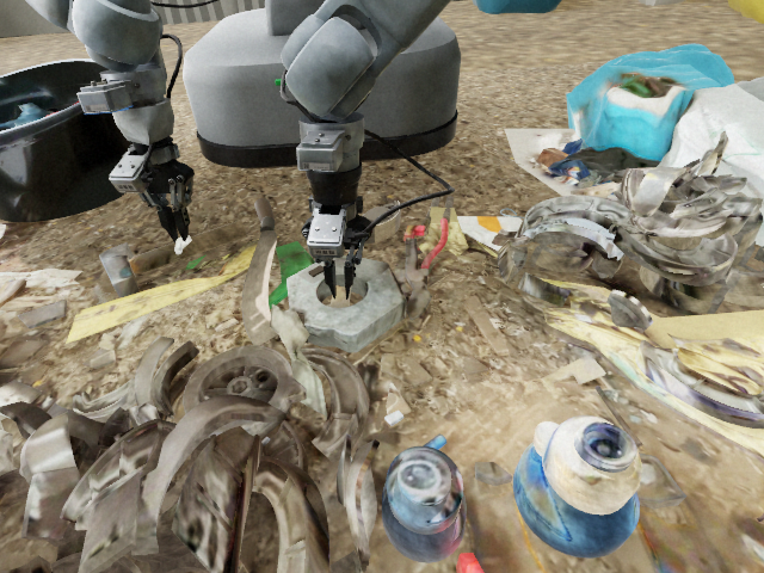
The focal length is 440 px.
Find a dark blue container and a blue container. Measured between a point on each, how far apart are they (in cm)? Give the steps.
Dark blue container: at (425, 492), depth ≈ 34.3 cm
Blue container: at (589, 466), depth ≈ 34.7 cm
Gap in the image plane ≈ 13.2 cm
Depth gap = 34.7 - 34.3 = 0.4 cm
Distance = √(gap in the image plane² + depth gap²) = √(13.2² + 0.4²) = 13.2 cm
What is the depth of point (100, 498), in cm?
35.5
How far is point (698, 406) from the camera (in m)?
0.50
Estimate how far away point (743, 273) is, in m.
0.60
